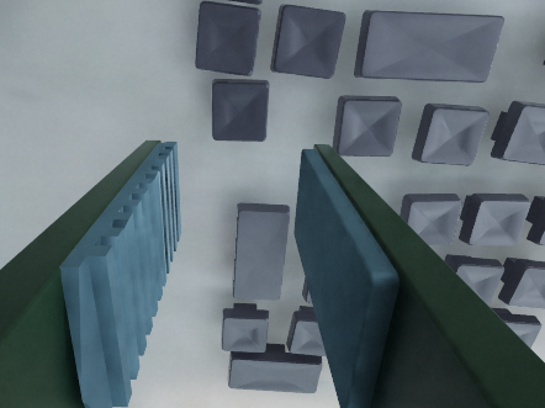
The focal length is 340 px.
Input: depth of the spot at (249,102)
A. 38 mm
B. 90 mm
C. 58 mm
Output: B. 90 mm
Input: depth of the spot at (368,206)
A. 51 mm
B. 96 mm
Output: A. 51 mm
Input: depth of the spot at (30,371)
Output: 30 mm
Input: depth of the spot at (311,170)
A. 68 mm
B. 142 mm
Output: A. 68 mm
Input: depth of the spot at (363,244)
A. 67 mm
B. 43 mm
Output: B. 43 mm
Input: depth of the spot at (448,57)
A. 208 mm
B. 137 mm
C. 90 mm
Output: C. 90 mm
